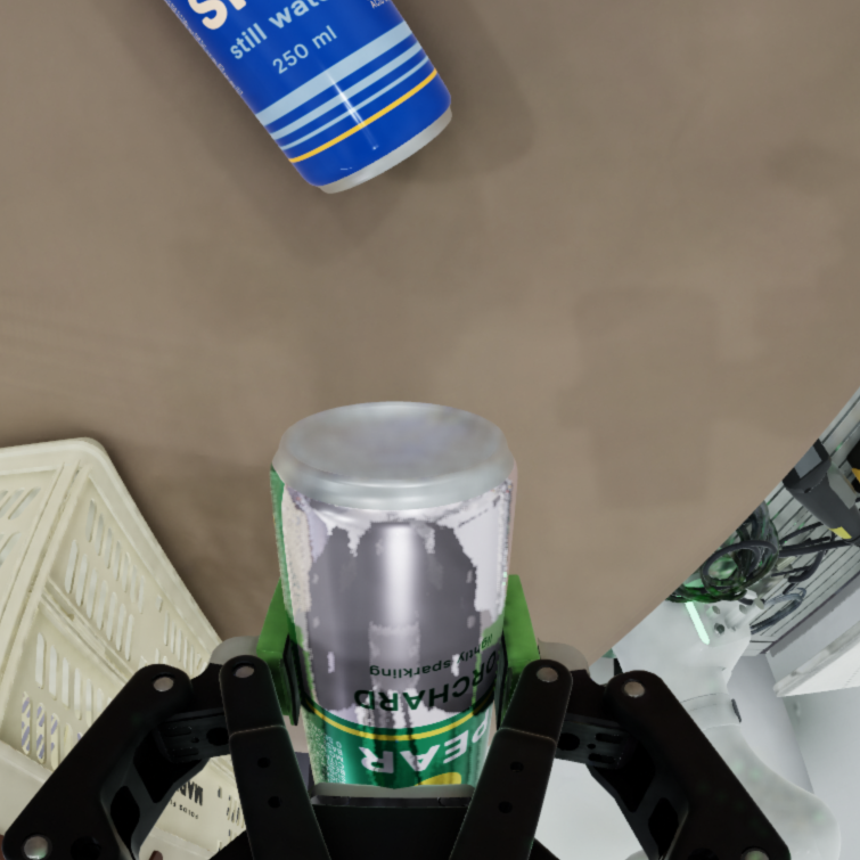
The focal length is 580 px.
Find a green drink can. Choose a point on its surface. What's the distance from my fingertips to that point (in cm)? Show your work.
Where the fingertips would meet: at (397, 600), depth ≈ 16.7 cm
Green drink can: at (363, 517), depth ≈ 10.0 cm
Forward = object depth − fingertip depth = 10.0 − 16.7 = -6.7 cm
Right of the fingertips ≈ -0.4 cm
Down from the fingertips ≈ -3.2 cm
Distance = √(forward² + right² + down²) = √((-6.7)² + (-0.4)² + (-3.2)²) = 7.4 cm
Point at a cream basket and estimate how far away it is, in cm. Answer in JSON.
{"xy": [89, 614], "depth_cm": 38.1}
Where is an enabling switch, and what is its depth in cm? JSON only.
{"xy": [817, 483], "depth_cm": 48.1}
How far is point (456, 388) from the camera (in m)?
0.268
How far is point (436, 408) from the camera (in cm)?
14.0
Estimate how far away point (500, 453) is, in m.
0.113
